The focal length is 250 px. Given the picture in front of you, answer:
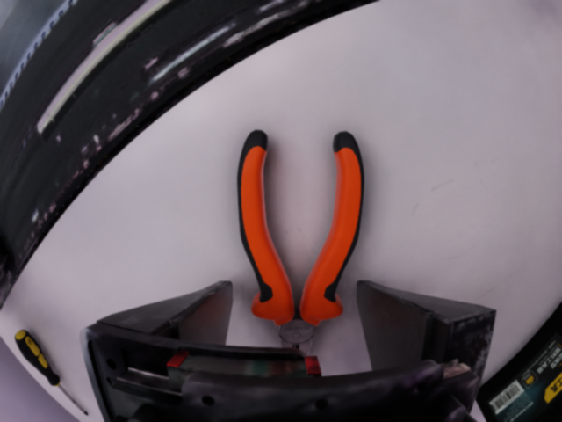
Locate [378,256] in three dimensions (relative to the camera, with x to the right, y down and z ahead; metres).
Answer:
(0.054, 0.025, 0.129)

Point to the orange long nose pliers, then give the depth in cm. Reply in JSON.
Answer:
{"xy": [257, 234], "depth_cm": 10.8}

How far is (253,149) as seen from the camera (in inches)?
3.90

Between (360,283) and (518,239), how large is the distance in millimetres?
137

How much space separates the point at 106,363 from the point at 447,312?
9.8 centimetres

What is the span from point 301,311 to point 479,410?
0.385m

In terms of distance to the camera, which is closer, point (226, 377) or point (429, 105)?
point (226, 377)

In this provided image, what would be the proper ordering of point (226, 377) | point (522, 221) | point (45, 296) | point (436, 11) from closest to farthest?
point (226, 377)
point (436, 11)
point (522, 221)
point (45, 296)

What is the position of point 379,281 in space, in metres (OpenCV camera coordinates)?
(0.058, 0.041, 0.134)

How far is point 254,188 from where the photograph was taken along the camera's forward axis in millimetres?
102

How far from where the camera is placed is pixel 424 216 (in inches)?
4.82

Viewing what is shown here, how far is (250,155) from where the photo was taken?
0.099m

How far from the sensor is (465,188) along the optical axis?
11.7cm

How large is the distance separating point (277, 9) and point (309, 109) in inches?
2.19

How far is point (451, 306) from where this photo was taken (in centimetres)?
6.5

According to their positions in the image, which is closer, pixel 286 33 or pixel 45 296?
pixel 286 33

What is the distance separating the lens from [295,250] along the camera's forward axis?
5.08 inches

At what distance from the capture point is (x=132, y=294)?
14.2cm
